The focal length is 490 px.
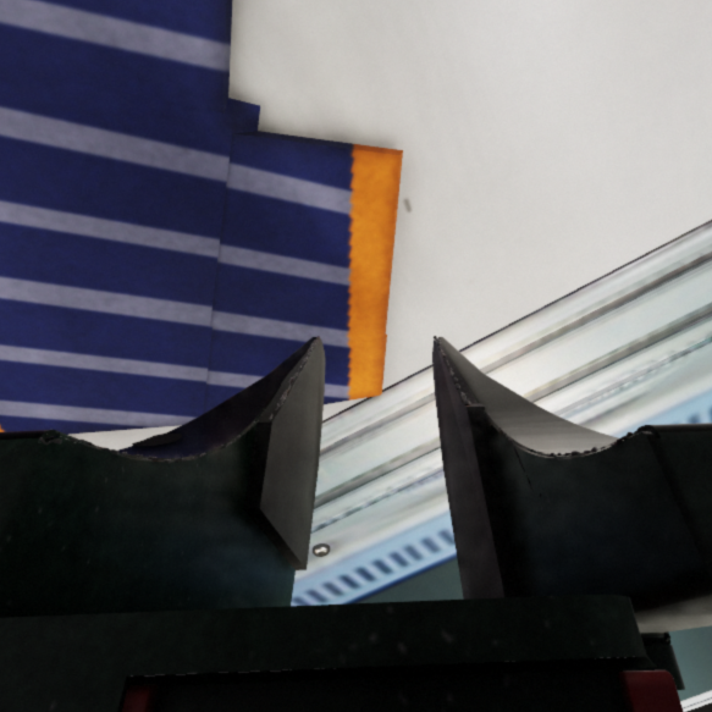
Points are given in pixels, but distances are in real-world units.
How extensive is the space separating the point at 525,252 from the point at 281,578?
0.14 meters

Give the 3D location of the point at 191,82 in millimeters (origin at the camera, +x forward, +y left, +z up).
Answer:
(130, 44, 74)

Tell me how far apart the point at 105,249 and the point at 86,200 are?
16 millimetres

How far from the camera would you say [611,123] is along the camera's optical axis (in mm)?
150

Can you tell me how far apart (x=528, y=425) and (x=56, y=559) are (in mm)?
64

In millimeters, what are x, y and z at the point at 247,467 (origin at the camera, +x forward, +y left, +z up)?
(83, 18, -18)

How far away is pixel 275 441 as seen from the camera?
91 millimetres

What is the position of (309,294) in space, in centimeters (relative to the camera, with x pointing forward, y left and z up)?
(17.3, 1.6, 2.2)

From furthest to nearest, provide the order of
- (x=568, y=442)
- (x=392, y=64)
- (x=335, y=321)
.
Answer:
(x=335, y=321), (x=392, y=64), (x=568, y=442)

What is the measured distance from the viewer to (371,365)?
195 millimetres

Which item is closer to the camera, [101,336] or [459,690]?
[459,690]

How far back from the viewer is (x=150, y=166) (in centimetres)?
14.3

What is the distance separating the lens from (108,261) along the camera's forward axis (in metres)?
0.16

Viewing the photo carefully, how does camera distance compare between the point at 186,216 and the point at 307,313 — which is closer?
the point at 186,216

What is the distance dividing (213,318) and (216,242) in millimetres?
29

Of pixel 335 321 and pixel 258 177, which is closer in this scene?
pixel 258 177

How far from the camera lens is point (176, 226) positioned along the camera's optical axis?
154mm

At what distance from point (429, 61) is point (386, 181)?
0.04 m

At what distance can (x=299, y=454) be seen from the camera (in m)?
0.12

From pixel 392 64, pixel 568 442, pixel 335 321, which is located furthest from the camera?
pixel 335 321

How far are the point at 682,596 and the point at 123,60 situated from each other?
0.16 m

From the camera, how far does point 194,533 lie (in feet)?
0.21

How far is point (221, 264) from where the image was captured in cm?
16.3
